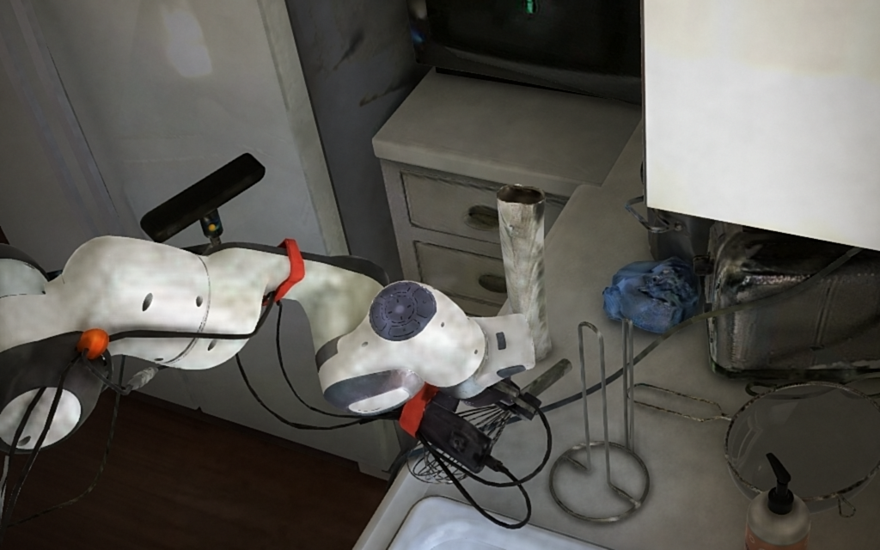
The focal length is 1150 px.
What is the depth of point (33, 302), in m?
1.00
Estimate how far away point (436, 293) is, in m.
1.21
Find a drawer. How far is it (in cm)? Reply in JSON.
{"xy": [437, 209], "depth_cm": 212.7}
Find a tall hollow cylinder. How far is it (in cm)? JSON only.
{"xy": [514, 206], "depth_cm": 144.2}
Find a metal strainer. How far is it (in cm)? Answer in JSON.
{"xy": [812, 436], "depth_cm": 144.0}
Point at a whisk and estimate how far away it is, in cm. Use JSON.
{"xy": [544, 380], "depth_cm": 149.9}
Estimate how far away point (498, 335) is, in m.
1.30
